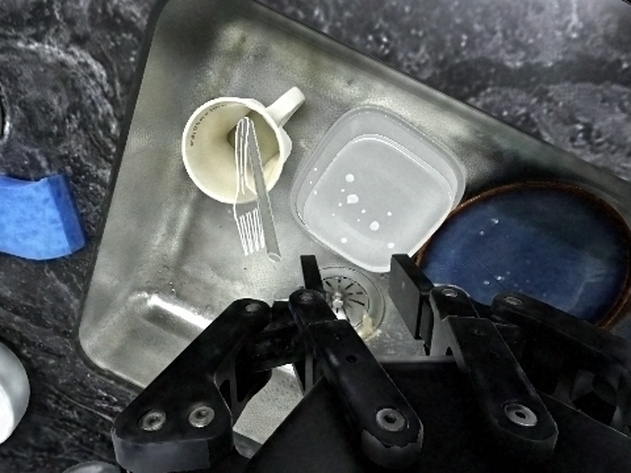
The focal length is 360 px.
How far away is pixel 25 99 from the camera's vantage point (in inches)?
10.91

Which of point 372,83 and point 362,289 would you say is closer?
point 372,83

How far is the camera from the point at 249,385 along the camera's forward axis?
0.113m

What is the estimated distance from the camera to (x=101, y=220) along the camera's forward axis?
0.313 meters

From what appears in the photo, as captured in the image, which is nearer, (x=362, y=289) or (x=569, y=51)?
(x=569, y=51)

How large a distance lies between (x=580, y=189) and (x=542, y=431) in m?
0.390

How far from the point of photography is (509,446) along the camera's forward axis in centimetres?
6.9

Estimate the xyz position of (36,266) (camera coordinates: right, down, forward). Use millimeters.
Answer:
(-275, 29, 333)

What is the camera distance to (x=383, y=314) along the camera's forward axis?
1.605ft

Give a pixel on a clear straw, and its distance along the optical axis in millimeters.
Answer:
[254, 153], 350 millimeters

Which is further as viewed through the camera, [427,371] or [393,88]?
[393,88]

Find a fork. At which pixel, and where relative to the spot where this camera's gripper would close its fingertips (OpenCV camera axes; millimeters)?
(243,205), offset (-81, -45, 148)

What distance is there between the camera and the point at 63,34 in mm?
258

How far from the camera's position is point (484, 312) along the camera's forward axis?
127mm

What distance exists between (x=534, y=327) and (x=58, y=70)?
346 millimetres

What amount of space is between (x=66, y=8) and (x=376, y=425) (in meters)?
0.336

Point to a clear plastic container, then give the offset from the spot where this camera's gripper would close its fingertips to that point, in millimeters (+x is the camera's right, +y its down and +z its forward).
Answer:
(346,189), offset (14, -65, 201)

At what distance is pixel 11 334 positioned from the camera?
0.367m

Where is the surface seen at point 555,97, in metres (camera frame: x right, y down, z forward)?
(0.157, -0.091, 0.253)

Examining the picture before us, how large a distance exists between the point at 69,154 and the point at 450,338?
326 millimetres
